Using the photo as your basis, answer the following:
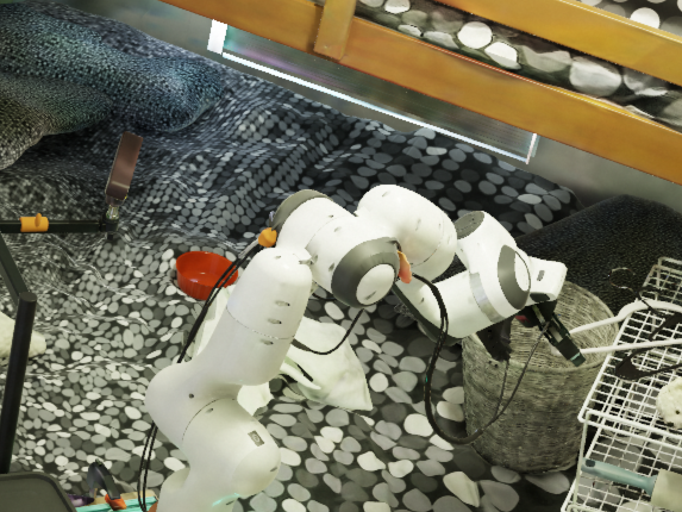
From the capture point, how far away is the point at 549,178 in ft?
17.925

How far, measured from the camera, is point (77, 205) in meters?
4.908

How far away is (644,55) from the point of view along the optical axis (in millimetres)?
4052

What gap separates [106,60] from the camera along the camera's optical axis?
5.308 meters

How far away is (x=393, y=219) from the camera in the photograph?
3650 millimetres

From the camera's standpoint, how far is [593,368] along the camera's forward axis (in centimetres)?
431.4

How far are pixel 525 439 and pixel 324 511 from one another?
404 millimetres

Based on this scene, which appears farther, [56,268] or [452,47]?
[56,268]

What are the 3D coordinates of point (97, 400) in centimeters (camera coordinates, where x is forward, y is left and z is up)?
(438.5, 42.7, -25.3)

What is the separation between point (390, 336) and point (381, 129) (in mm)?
780

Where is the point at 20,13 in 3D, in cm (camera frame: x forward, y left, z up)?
(541.2, 69.2, 52.4)

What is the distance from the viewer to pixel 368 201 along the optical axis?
3.673m

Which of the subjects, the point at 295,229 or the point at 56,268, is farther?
the point at 56,268

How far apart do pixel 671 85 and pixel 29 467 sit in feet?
4.096

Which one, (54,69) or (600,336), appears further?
(54,69)

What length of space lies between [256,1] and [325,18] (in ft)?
0.443

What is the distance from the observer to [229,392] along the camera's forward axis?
3701mm
